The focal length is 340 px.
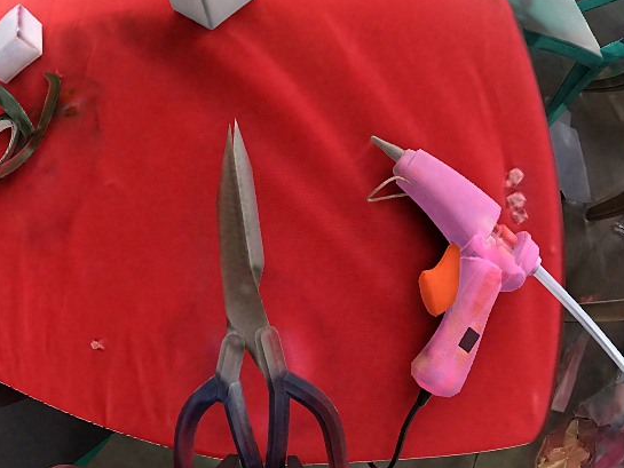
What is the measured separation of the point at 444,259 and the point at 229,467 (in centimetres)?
14.4

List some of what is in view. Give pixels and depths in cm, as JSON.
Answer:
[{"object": "scissors", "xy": [243, 263], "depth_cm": 13.0}, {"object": "pink glue gun", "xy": [475, 258], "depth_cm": 16.4}, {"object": "green floral tape roll", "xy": [2, 121], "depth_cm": 17.3}]

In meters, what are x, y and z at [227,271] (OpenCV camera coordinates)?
(-0.033, 0.015, 0.129)

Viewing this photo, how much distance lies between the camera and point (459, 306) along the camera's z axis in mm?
164

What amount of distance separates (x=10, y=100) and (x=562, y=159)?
3.730 feet

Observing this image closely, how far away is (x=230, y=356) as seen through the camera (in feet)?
0.398

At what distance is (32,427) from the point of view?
8.45 inches

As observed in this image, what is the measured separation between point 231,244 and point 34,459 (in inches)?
14.34

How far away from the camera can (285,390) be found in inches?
4.78

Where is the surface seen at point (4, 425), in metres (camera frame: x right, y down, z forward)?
(-0.272, 0.175, 0.173)

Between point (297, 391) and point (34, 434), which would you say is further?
point (34, 434)

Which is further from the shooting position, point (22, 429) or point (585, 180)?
point (585, 180)

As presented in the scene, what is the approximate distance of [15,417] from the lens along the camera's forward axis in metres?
0.190

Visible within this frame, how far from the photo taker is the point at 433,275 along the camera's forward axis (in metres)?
0.169

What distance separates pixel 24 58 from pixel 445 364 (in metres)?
0.382

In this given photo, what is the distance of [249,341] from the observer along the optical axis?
126 millimetres

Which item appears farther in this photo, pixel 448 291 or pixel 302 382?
pixel 448 291

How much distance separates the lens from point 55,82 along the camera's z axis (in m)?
0.187
